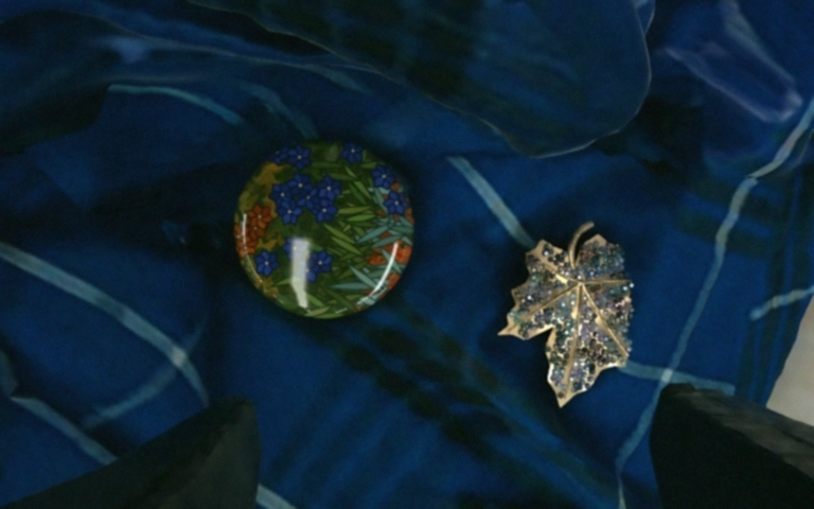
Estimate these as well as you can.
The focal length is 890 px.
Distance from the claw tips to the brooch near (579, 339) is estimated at 11 centimeters.
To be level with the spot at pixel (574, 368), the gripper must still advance 7 centimeters.
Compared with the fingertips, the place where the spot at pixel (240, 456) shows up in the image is lower.
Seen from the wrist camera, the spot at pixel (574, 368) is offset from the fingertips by 3 centimeters to the right.
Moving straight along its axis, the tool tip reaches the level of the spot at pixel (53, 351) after 5 centimeters.
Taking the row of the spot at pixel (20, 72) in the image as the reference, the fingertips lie below it.
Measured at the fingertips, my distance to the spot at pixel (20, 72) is 11 centimeters.
